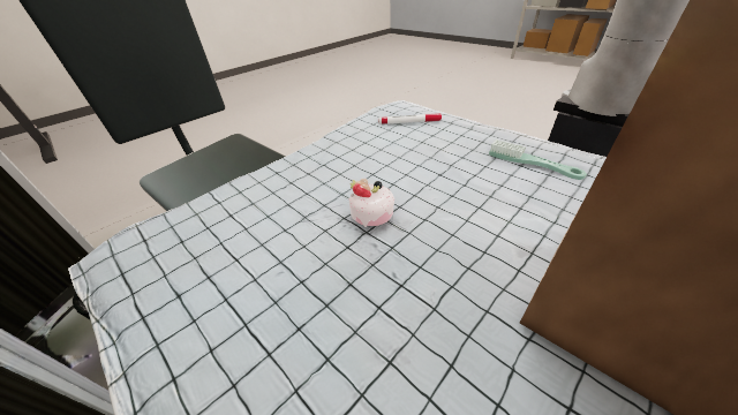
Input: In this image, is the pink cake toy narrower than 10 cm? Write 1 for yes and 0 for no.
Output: 1
